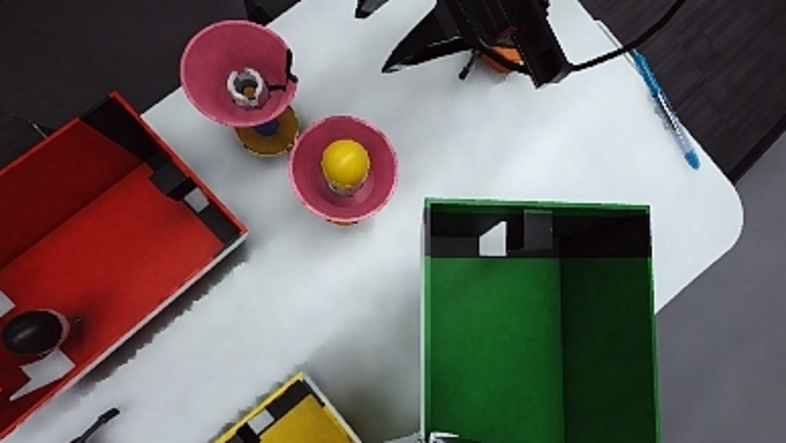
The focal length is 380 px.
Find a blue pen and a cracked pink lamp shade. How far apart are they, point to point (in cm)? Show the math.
Blue pen: at (657, 92), depth ~ 39.0 cm
Cracked pink lamp shade: at (275, 57), depth ~ 25.7 cm
Gap across the image ~ 34.6 cm
Depth gap = 39.0 - 25.7 = 13.3 cm
Distance = sqrt(gap across the image**2 + depth gap**2) = sqrt(34.6**2 + 13.3**2) = 37.1 cm
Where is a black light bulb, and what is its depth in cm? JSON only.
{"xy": [47, 324], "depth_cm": 24.5}
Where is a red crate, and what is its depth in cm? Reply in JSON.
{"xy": [104, 179], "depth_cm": 29.1}
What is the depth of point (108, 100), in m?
0.25
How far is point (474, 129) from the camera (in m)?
0.36
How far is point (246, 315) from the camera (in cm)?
31.2
